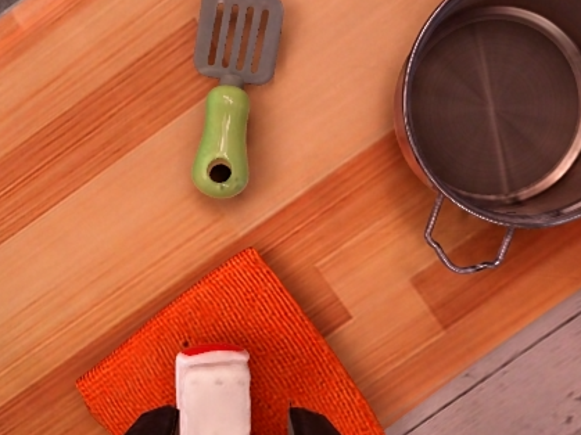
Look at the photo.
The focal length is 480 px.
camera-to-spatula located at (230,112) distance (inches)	7.6
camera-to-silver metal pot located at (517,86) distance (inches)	8.7
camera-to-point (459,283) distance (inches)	8.9
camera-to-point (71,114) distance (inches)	7.9
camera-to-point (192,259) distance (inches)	8.3
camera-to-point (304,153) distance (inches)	8.4
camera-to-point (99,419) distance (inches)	8.1
